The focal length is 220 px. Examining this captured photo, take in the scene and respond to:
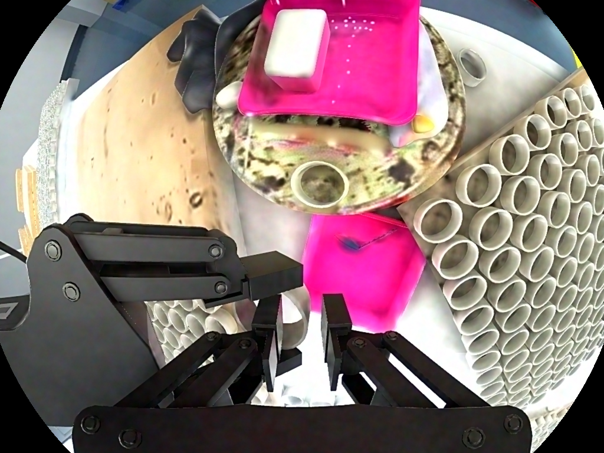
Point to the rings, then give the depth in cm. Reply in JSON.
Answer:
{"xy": [493, 390], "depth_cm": 13.7}

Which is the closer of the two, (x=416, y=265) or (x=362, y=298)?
(x=416, y=265)

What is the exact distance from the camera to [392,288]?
19.6 cm

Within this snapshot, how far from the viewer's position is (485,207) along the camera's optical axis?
0.428 feet

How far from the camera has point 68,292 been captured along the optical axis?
0.094 feet

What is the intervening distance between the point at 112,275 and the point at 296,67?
125 mm

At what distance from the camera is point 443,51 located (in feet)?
0.33

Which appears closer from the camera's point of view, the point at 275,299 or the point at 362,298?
the point at 275,299

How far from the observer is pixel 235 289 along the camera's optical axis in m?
0.06

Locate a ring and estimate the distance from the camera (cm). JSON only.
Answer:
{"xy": [295, 398], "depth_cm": 26.3}

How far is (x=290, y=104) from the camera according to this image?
13.7 centimetres

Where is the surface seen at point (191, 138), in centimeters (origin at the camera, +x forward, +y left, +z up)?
(18.1, 10.3, 8.2)

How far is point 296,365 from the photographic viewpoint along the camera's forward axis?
0.08 m

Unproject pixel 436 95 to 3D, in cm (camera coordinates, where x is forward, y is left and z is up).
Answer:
(10.6, -8.5, 8.2)

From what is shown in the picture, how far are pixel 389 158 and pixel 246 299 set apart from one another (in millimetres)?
117

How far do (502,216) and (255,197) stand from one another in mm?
222

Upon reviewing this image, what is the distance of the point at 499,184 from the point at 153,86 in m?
0.35

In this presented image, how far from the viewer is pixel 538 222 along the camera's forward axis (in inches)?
4.32

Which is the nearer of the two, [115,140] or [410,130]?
[410,130]
